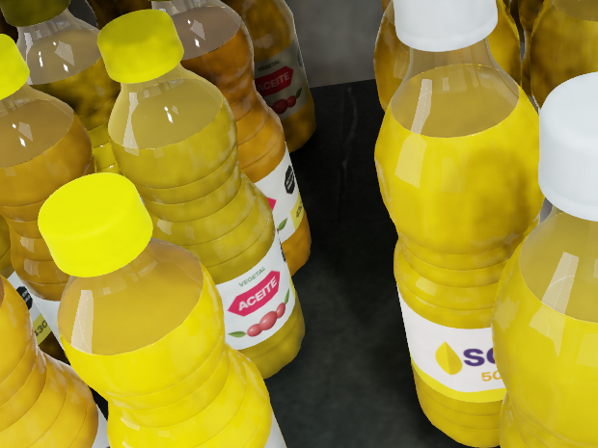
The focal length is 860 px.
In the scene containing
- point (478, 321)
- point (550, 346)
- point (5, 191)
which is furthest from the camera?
point (5, 191)

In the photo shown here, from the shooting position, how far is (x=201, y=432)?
302 mm

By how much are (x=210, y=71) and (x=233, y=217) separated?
0.07 metres

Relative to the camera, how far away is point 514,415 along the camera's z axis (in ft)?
0.89

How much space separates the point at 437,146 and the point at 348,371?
0.19 metres

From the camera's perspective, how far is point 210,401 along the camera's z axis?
0.30 m

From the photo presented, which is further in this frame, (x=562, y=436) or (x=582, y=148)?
(x=562, y=436)

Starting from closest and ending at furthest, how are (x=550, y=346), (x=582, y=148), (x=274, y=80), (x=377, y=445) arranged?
(x=582, y=148), (x=550, y=346), (x=377, y=445), (x=274, y=80)

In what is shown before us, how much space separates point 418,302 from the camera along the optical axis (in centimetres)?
33.7

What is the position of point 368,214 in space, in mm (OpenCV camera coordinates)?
(43, -6, 528)

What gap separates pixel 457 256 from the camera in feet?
1.02

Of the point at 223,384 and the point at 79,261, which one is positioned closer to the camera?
the point at 79,261

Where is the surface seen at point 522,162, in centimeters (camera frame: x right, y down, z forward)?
(7.5, -2.1, 29.0)

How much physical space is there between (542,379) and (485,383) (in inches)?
5.01

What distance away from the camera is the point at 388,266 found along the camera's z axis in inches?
19.37

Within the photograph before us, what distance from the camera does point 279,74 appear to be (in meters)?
0.55

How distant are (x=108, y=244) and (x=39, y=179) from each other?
128mm

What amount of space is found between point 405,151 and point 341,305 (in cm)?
19.7

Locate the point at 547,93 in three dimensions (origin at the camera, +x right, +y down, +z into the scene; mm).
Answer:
(99, -52, 343)

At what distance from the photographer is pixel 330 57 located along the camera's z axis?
0.69 m

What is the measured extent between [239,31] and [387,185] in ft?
0.47

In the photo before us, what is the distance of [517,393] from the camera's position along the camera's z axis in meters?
0.24
